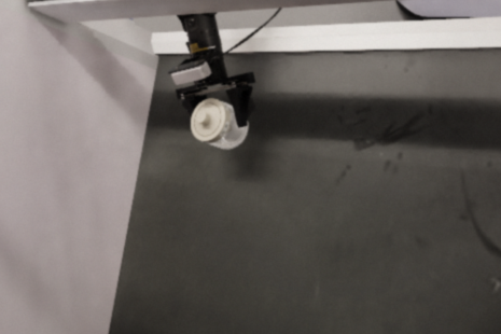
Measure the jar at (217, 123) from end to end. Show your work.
Actual span ≈ 10.3 cm
Opposite edges: (193, 114), (246, 134)
Span in pixels = √((246 - 193)² + (134 - 114)²) = 57 px
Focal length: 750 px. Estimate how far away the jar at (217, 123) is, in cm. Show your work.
Depth = focal length · actual span / span in pixels = 750 · 10.3 / 57 = 135.5 cm
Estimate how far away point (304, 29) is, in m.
1.386
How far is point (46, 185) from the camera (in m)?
1.417
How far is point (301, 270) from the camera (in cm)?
129.1
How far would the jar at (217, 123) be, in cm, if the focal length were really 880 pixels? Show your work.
Depth = focal length · actual span / span in pixels = 880 · 10.3 / 57 = 159.0 cm
